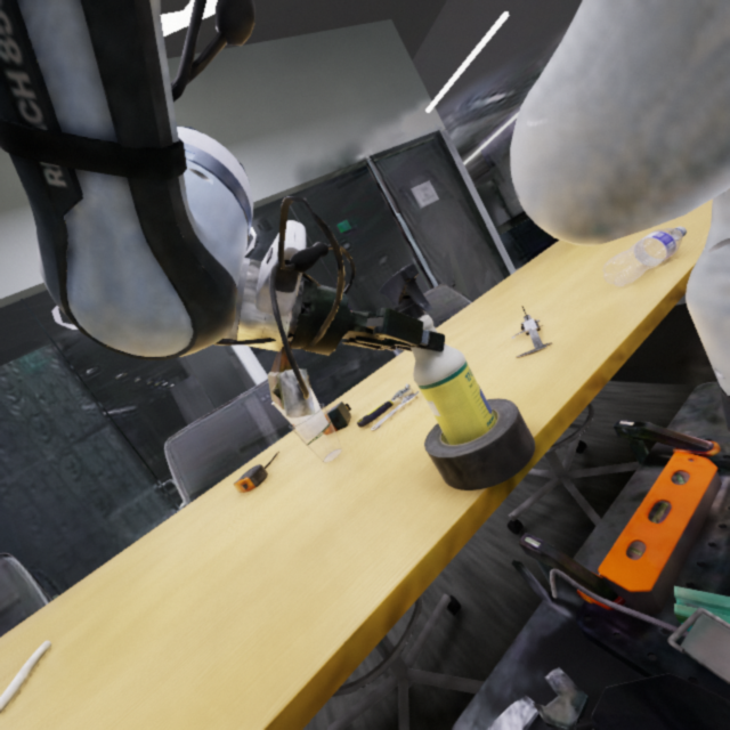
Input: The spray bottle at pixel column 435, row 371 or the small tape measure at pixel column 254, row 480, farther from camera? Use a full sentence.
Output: Between the spray bottle at pixel column 435, row 371 and the small tape measure at pixel column 254, row 480, the object deeper in the scene is the small tape measure.
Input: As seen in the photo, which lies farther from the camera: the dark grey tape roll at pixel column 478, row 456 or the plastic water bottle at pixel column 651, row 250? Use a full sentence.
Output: Comparing the plastic water bottle at pixel column 651, row 250 and the dark grey tape roll at pixel column 478, row 456, the more distant object is the plastic water bottle.
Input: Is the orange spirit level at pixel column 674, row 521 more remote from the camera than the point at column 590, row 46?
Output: yes
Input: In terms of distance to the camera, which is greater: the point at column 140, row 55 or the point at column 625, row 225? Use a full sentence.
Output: Comparing the point at column 625, row 225 and the point at column 140, row 55, the more distant object is the point at column 625, row 225.
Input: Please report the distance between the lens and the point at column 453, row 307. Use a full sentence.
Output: The photo places the point at column 453, row 307 at a depth of 1.654 metres.
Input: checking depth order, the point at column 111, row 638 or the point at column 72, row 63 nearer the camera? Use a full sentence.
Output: Depth-wise, of the point at column 111, row 638 and the point at column 72, row 63, the nearer is the point at column 72, row 63.
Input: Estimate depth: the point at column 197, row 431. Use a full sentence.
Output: The z-distance from the camera to the point at column 197, row 431 is 1.209 metres.
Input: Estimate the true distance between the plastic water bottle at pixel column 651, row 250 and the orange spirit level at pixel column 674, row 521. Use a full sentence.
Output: Measured point to point, the plastic water bottle at pixel column 651, row 250 and the orange spirit level at pixel column 674, row 521 are 0.623 metres apart.
